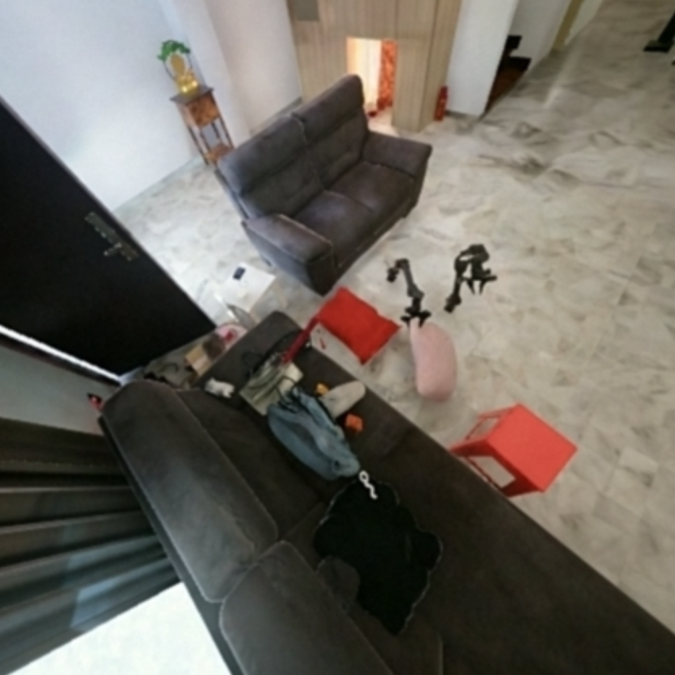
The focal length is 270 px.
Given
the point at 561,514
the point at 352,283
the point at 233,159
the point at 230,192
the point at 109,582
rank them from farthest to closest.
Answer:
1. the point at 352,283
2. the point at 230,192
3. the point at 233,159
4. the point at 561,514
5. the point at 109,582

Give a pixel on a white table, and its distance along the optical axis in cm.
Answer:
(260, 285), 186.5 cm

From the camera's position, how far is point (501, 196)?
252.9 cm

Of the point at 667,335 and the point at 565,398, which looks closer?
the point at 565,398

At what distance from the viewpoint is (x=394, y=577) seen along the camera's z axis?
938mm

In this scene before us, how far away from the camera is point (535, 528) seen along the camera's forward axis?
1093 mm

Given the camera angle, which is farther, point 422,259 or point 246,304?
point 422,259

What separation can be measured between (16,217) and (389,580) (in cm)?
199.0

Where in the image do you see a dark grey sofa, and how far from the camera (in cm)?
(291, 188), 194.5 cm

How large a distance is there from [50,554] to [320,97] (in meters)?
2.745

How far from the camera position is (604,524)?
1436 millimetres

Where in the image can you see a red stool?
[533, 452]

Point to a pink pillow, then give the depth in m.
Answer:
(428, 349), 1.611 m

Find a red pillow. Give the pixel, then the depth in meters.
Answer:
(362, 318), 1.941 meters

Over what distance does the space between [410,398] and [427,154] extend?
1865mm

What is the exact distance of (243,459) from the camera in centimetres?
106.5

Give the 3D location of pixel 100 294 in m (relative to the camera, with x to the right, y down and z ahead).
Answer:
(-1.371, -0.265, 1.438)

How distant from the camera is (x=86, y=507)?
90.1 centimetres

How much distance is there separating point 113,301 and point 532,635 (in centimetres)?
234.7

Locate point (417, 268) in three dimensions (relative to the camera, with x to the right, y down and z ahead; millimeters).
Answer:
(646, -600, 2239)

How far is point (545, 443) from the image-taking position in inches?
46.88

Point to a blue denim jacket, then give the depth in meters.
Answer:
(339, 457), 1.081 meters

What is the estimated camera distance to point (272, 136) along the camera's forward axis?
1.705 metres
